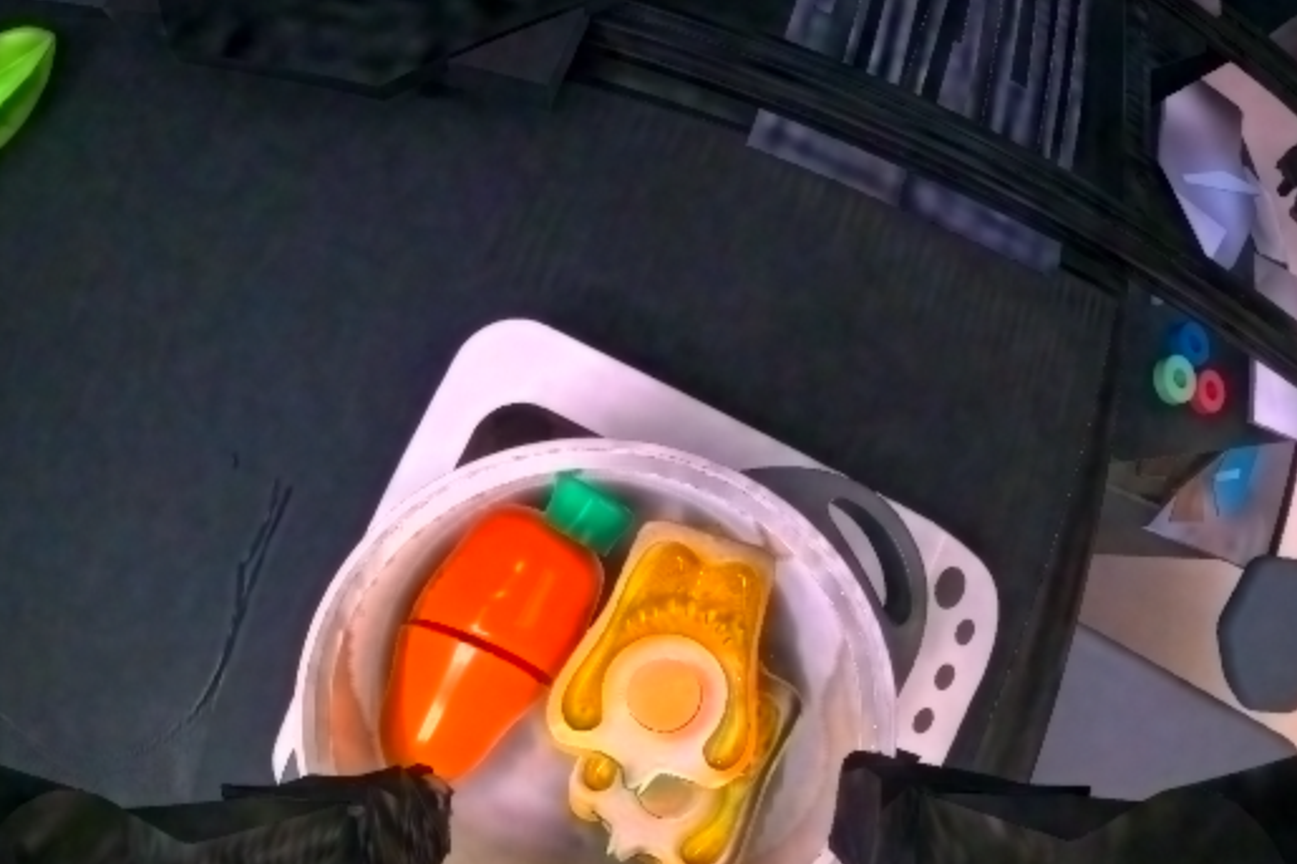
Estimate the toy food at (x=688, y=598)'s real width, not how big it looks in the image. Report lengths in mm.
approx. 39 mm
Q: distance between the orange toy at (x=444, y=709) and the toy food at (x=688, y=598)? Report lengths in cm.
approx. 6 cm
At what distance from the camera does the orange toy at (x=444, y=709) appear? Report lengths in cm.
approx. 15 cm
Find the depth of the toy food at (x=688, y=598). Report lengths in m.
approx. 0.16 m
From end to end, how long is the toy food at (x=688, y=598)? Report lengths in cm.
approx. 6 cm
